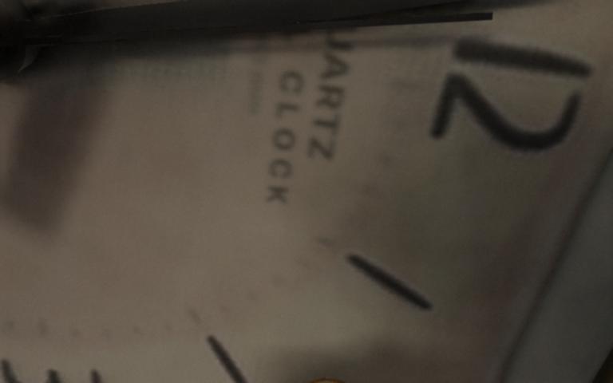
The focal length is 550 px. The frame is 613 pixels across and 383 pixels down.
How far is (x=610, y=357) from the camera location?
9.6cm

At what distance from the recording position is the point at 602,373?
0.321 feet

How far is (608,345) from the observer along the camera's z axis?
96 mm

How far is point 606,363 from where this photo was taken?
9.7cm

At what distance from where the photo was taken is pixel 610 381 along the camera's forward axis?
97 millimetres

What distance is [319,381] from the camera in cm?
8.5

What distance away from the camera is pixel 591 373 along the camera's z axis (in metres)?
0.100

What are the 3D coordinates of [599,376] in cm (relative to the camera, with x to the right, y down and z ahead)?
(5.3, 3.3, 9.8)

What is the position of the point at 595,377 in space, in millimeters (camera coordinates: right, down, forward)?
(52, 34, 99)

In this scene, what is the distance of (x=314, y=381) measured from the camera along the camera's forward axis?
85 millimetres

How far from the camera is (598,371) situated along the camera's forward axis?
98mm
